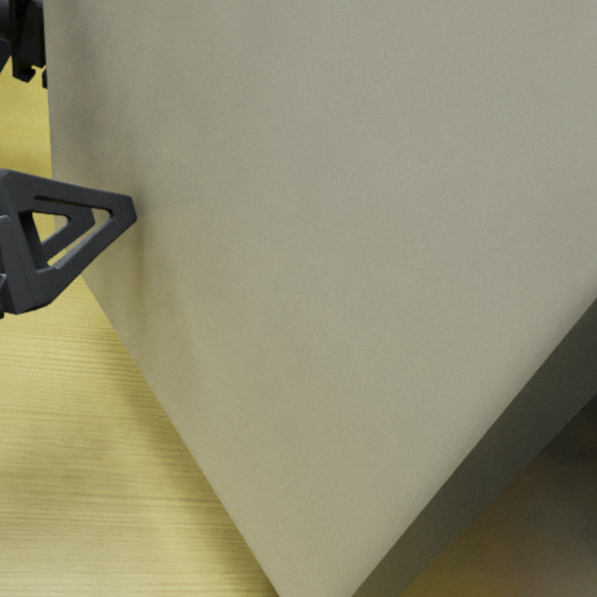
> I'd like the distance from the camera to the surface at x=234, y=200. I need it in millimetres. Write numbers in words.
Two hundred fifty-eight millimetres
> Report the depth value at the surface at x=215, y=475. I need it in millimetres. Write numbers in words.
Three hundred seventy millimetres
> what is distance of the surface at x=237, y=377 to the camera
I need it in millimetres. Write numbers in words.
Three hundred six millimetres
